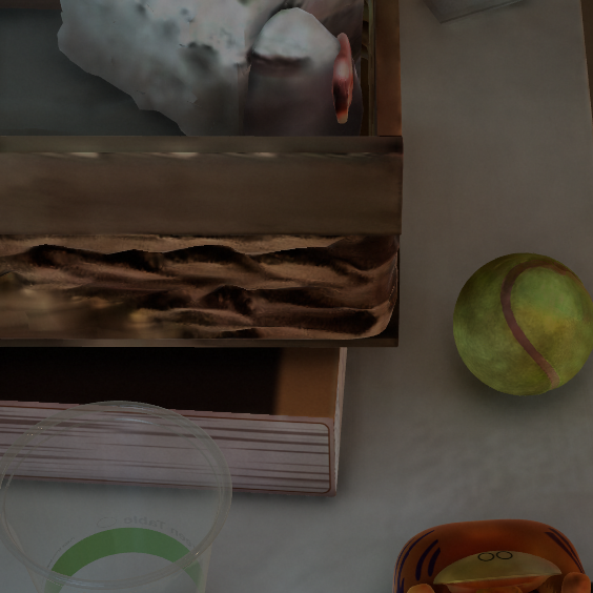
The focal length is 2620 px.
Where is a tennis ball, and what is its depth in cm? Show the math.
Location: (536, 339)
Edges: (473, 273), (575, 374)
Size in pixels = √((575 - 473)² + (374 - 273)²) = 144 px
True size ≈ 6.3 cm
Depth = focal length · true size / size in pixels = 2620 · 6.3 / 144 = 114.6 cm
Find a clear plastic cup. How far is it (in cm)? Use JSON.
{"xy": [130, 522], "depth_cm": 106.5}
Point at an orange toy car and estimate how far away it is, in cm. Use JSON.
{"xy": [481, 586], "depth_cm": 102.7}
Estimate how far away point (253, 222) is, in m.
1.047
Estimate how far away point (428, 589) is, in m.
1.025
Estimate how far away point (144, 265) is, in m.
1.069
